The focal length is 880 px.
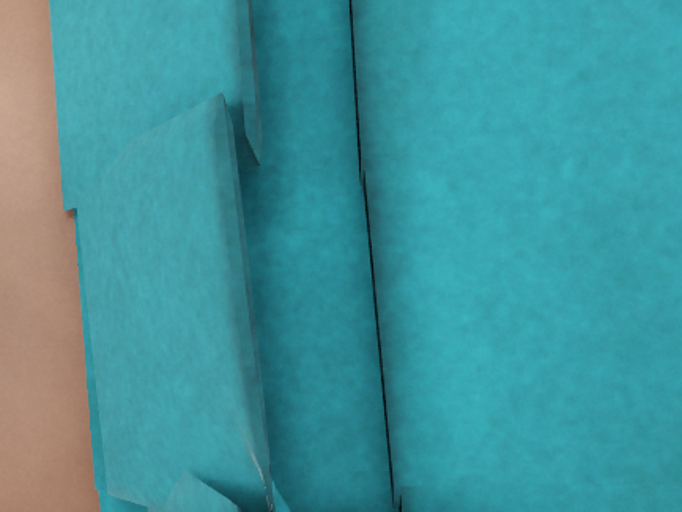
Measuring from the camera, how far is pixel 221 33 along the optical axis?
17.2 cm

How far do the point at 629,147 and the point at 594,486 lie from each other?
69mm

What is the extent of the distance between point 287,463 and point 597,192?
9.4cm

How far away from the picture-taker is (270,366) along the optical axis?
0.681ft

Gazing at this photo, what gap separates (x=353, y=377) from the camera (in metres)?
0.201

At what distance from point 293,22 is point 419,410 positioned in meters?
0.092

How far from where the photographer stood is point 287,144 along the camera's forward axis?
20.4 centimetres

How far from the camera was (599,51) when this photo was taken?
177 millimetres

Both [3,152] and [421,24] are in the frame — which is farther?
[3,152]

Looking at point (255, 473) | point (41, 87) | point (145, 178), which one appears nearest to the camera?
point (255, 473)

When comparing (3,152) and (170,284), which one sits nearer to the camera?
(170,284)

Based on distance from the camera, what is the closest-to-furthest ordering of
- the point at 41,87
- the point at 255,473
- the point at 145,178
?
the point at 255,473 < the point at 145,178 < the point at 41,87

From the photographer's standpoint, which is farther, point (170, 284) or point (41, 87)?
point (41, 87)

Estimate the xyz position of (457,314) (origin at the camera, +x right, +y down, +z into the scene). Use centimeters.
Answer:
(2.5, 1.2, 18.8)

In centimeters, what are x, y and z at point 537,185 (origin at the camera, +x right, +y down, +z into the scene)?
(4.1, -1.5, 18.2)

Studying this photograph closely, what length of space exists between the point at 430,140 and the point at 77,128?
0.087m

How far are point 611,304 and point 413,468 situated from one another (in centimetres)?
5.5

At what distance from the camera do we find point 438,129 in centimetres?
18.8

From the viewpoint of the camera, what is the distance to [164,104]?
0.613 ft

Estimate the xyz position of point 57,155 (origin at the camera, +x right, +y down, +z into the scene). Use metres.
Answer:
(-0.074, -0.026, 0.231)

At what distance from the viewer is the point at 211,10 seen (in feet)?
0.569

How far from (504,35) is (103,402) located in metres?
0.128

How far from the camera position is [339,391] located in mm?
202
